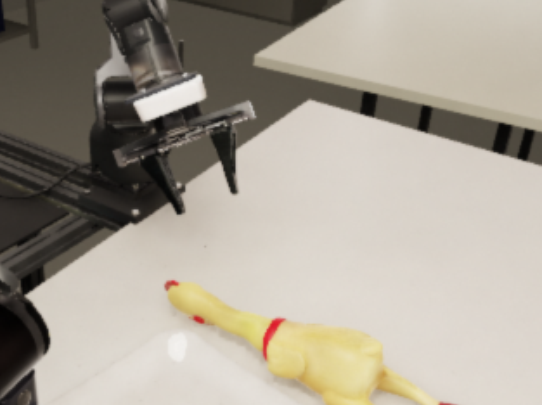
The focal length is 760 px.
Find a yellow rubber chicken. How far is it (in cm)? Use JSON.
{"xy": [340, 353], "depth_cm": 78.4}
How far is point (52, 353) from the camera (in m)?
0.871
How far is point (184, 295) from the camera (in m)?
0.894
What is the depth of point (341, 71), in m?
1.666
